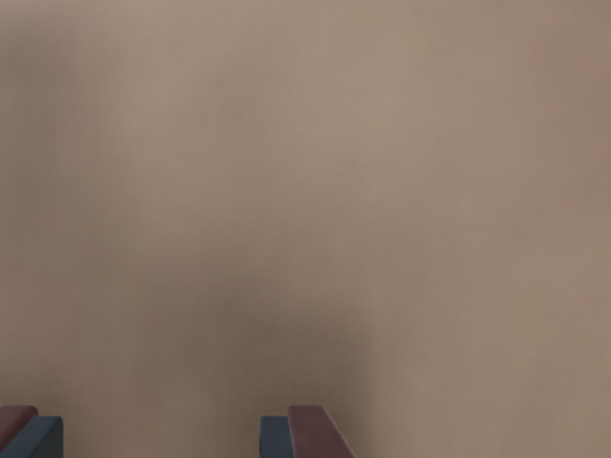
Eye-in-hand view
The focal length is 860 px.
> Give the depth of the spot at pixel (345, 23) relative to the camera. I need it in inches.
About 4.9 in.
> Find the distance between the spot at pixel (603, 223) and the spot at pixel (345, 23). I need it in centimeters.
Looks like 4.6 cm.
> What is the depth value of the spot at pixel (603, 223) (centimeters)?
It's roughly 12.6 cm from the lens.
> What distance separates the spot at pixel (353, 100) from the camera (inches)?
4.9 in, roughly.
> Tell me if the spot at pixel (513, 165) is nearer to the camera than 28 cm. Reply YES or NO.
YES.
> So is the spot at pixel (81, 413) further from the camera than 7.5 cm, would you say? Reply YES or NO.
YES.
